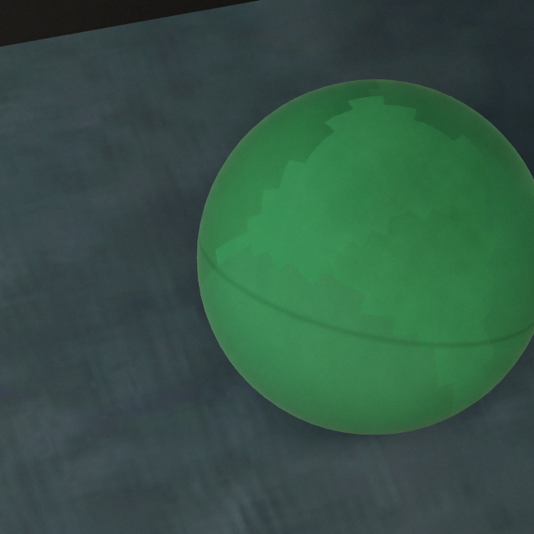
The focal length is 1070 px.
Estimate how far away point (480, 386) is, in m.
0.187
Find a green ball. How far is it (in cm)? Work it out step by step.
Position in the image: (381, 261)
Endpoints: (374, 79), (374, 434)
Span in pixels = 434 - 79 = 355 px
Physical span ≈ 6.1 cm
Distance from the camera = focal length * physical span / span in pixels = 1070 * 6.1 / 355 = 18.4 cm
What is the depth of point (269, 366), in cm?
18.3
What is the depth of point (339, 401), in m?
0.182
